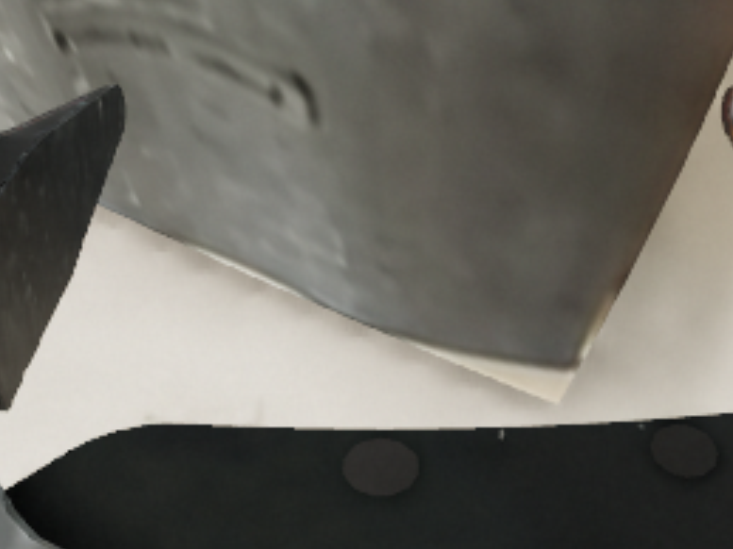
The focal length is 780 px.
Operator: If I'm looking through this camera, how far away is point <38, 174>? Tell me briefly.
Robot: 88 mm from the camera.
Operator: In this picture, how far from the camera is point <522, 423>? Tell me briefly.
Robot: Approximately 276 mm.
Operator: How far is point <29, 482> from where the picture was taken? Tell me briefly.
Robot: I'd say 45 mm.
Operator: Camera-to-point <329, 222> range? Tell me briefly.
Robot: Point <329, 222> sits about 226 mm away.
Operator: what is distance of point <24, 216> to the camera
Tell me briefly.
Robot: Estimated at 84 mm.
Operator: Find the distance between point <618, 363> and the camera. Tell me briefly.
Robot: Its depth is about 286 mm.
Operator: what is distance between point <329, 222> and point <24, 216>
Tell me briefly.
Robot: Around 145 mm, point to point.
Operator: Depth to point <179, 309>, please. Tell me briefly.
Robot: Somewhere near 302 mm.
